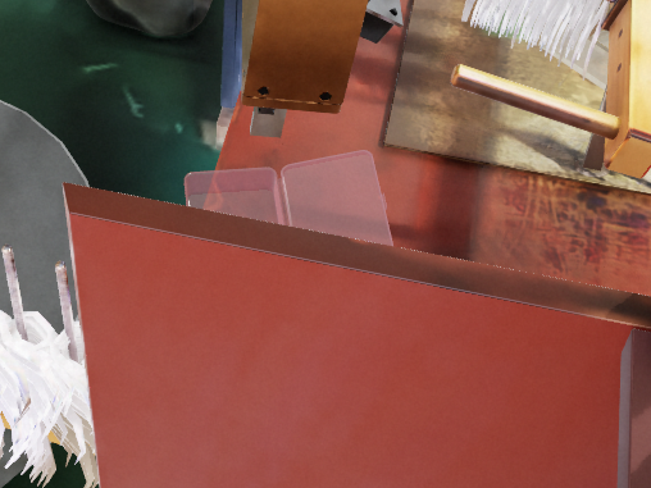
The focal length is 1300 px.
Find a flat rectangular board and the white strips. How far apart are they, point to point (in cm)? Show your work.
Flat rectangular board: at (560, 135), depth ~ 87.6 cm
White strips: at (28, 406), depth ~ 62.5 cm
Difference in the image plane ~ 33.5 cm
Depth difference = 87.6 - 62.5 = 25.1 cm
Total distance = sqrt(difference in the image plane**2 + depth difference**2) = sqrt(33.5**2 + 25.1**2) = 41.9 cm
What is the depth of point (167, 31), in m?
2.15
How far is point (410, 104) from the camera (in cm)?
89.0
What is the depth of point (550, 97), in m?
0.68
